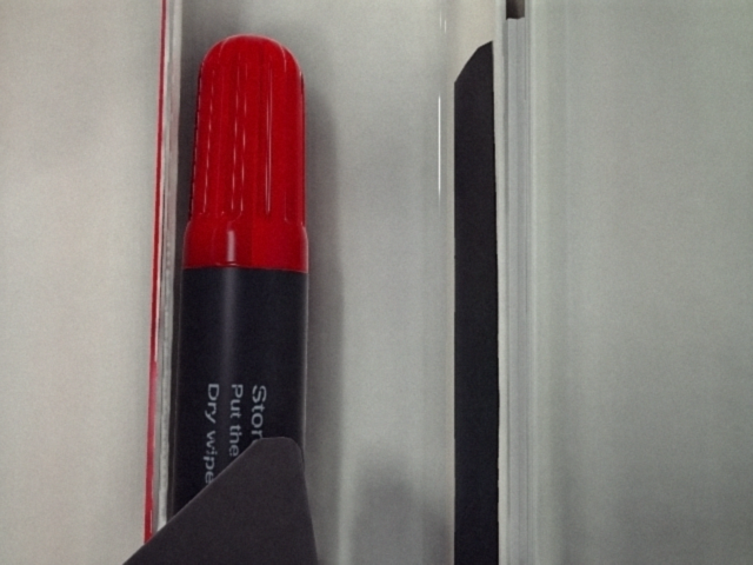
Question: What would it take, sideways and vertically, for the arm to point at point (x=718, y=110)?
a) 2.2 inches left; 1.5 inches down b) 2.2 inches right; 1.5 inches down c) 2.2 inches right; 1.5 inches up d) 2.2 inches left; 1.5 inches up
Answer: c)

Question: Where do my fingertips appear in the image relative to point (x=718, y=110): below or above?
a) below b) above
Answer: a)

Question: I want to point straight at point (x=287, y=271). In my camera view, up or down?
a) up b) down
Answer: a)

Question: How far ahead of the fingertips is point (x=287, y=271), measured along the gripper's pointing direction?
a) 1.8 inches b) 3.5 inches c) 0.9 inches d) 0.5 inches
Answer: c)

